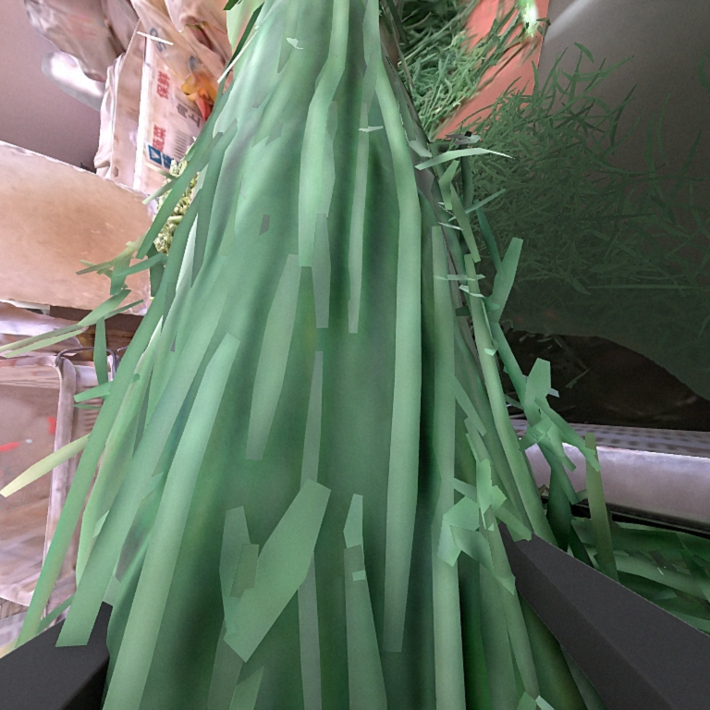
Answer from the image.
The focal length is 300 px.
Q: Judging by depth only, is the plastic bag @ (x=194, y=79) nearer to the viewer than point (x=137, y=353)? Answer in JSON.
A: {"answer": false}
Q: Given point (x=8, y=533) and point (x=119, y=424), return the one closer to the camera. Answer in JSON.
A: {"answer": "point (x=119, y=424)"}
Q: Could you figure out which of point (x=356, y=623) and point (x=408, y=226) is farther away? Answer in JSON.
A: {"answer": "point (x=408, y=226)"}
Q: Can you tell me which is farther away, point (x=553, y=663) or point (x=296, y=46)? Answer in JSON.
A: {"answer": "point (x=296, y=46)"}
